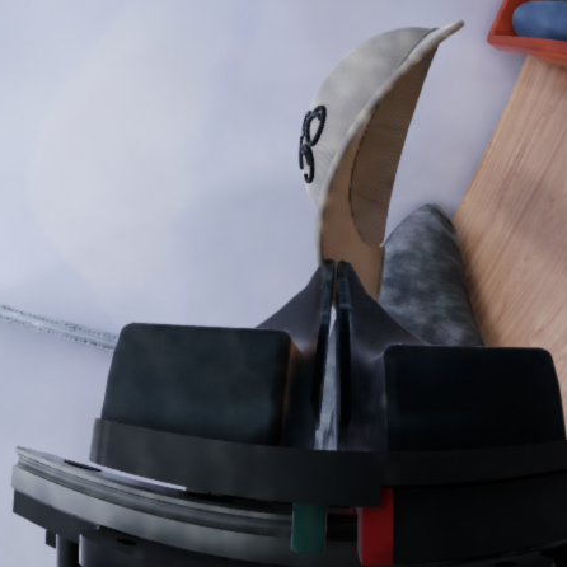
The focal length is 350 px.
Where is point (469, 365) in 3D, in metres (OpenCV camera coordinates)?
(0.019, 0.008, 0.031)

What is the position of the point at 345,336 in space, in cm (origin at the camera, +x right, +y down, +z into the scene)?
(1.6, 1.4, 8.9)

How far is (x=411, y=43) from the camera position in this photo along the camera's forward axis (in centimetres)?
16.2

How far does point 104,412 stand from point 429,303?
1.337 feet

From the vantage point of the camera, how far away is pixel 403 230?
0.470m

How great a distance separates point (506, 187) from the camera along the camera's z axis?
396mm

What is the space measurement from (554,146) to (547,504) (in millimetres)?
449

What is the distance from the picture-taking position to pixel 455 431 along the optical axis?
2.8 cm

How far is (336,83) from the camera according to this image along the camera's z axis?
17.7cm

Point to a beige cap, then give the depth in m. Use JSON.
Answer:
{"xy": [347, 108], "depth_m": 0.170}

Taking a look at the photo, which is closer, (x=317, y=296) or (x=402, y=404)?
(x=402, y=404)

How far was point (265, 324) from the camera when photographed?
0.080 m

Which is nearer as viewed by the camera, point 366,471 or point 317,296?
point 366,471

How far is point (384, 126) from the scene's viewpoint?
341 mm

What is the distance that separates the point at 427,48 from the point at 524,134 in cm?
40.8

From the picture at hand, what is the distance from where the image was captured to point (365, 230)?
31.3 centimetres

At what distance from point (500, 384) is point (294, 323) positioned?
0.180 ft

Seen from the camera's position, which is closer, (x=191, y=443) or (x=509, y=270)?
(x=191, y=443)
